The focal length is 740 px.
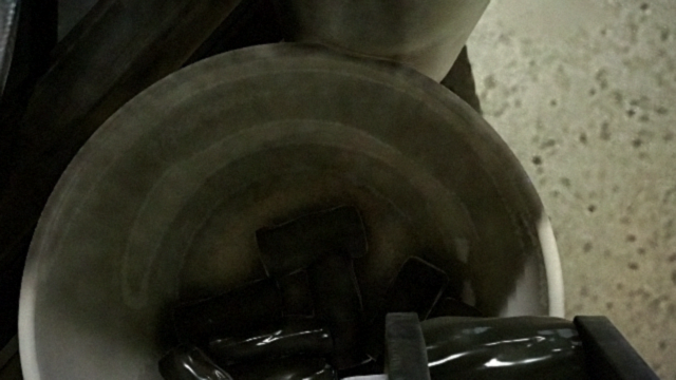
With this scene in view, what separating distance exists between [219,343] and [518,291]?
109mm

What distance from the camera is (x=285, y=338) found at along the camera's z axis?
10.65 inches

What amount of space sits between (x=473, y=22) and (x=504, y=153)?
40 mm

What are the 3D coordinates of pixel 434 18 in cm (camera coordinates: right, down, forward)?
(2.5, -4.4, 18.8)

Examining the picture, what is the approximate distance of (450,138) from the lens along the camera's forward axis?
0.238 m

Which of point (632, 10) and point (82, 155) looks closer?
point (82, 155)

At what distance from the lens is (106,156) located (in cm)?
22.7

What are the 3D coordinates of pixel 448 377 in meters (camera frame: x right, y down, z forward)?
(0.024, 0.040, 0.158)

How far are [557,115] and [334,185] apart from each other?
0.095 m

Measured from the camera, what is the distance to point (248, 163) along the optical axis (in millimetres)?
282

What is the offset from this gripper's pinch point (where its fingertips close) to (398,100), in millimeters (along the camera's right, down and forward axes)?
(-15, -65, 69)

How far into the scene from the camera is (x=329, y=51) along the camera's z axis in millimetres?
221

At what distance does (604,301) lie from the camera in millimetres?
293

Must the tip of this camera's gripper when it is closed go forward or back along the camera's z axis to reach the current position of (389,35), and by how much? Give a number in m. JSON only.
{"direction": "forward", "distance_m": 0.028}

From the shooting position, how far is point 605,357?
0.144 m

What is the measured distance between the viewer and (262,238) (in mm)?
277

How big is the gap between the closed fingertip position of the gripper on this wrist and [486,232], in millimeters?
84

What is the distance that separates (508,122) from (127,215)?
15.3 cm

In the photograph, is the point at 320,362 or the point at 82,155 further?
the point at 320,362

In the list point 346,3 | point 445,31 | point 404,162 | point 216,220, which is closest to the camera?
point 346,3

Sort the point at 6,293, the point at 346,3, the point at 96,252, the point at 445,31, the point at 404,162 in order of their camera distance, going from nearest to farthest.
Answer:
1. the point at 346,3
2. the point at 445,31
3. the point at 96,252
4. the point at 404,162
5. the point at 6,293

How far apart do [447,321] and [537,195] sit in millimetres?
66

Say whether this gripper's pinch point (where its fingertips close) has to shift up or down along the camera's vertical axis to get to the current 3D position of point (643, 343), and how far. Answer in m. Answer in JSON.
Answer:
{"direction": "down", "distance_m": 0.024}

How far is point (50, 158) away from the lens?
0.245 m

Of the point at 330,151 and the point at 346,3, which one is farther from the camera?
the point at 330,151

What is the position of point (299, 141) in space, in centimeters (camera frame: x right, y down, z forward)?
(-1.4, -1.8, 27.8)

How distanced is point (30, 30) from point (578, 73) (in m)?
0.210
